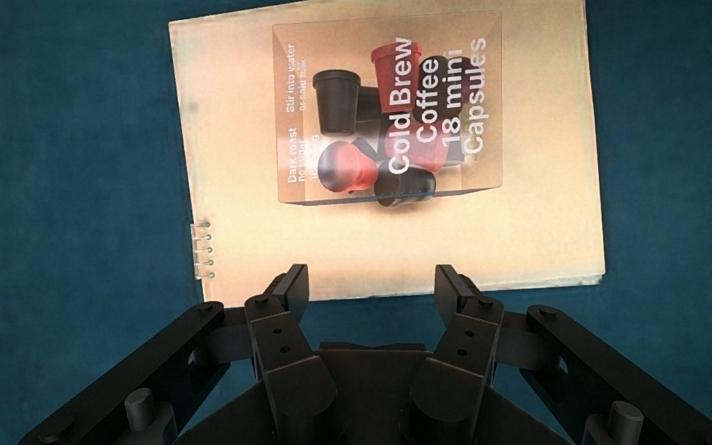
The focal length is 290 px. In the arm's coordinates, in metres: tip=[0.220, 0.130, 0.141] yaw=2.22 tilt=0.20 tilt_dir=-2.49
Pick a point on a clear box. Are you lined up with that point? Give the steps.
Clear box: pixel (352, 119)
Spot straight below the gripper: (370, 262)
Gap right in the image ≈ -0.009 m
Gap up in the image ≈ 0.082 m
Image right, in the arm's axes = (cos(yaw), sin(yaw)) = (cos(2.22), sin(2.22)) = (-0.605, 0.797)
Image up, in the arm's axes = (-sin(yaw), cos(yaw)) = (-0.797, -0.605)
Move = gap right × image right + gap up × image up = -0.009 × (-0.605, 0.797) + 0.082 × (-0.797, -0.605) = (-0.060, -0.057) m
New position = tip + move = (0.220, 0.130) + (-0.060, -0.057) = (0.160, 0.073) m
Distance to move = √((-0.060)² + (-0.057)²) = 0.083 m
Lined up (within 0.02 m)? 0.083 ≥ 0.02, so no
